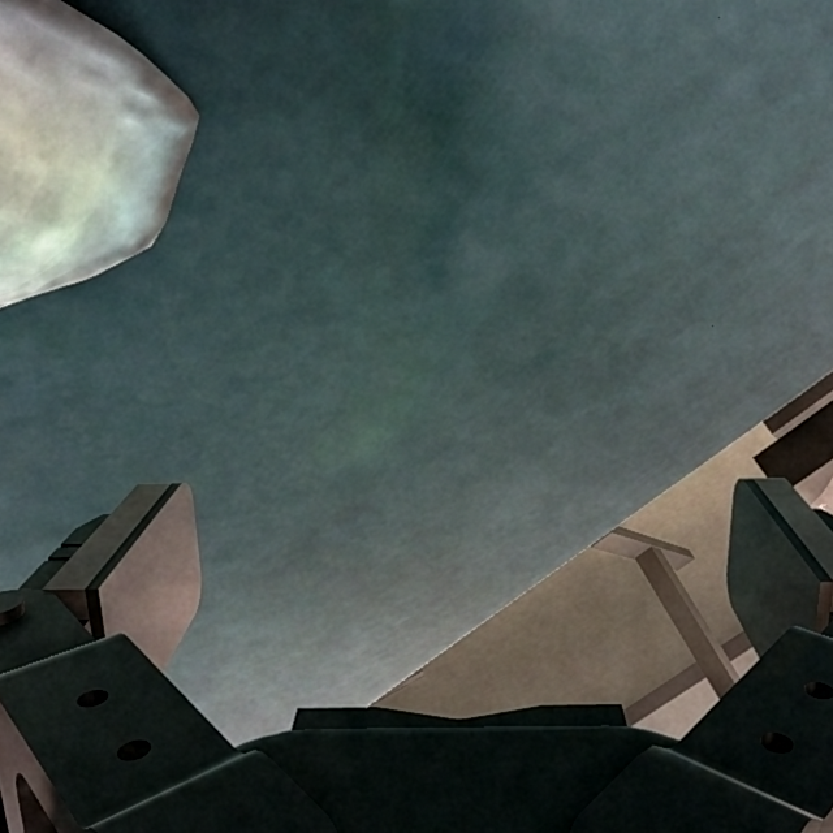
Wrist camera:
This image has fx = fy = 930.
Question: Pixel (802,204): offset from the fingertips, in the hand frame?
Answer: right 109 mm / up 37 mm / forward 165 mm

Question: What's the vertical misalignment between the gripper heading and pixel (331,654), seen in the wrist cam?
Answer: down 168 mm

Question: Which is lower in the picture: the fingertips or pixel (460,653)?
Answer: pixel (460,653)

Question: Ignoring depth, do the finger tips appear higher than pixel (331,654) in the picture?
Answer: yes

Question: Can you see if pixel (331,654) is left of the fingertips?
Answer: yes

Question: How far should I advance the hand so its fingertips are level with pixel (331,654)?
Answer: about 229 mm

